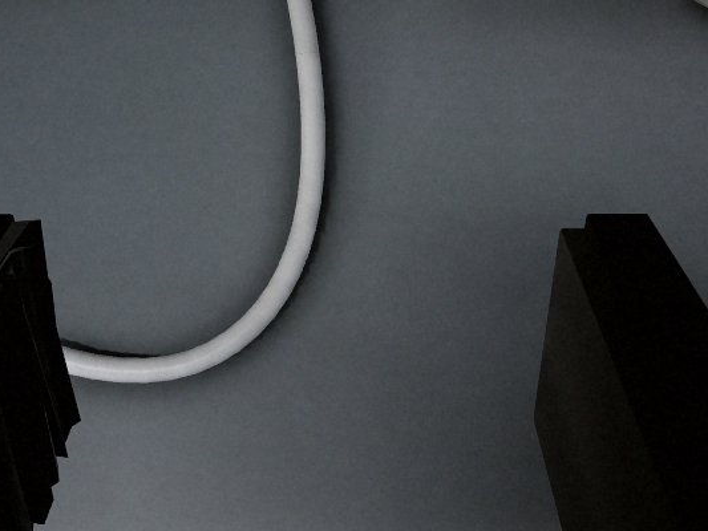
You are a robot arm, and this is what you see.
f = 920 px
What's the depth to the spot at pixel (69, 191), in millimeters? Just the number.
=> 281
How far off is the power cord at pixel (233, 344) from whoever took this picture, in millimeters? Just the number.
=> 264
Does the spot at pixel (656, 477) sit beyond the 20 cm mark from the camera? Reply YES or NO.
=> NO
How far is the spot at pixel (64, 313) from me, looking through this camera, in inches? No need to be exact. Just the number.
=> 11
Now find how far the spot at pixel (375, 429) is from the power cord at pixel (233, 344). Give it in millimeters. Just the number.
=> 48
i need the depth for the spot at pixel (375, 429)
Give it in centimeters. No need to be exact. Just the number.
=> 27
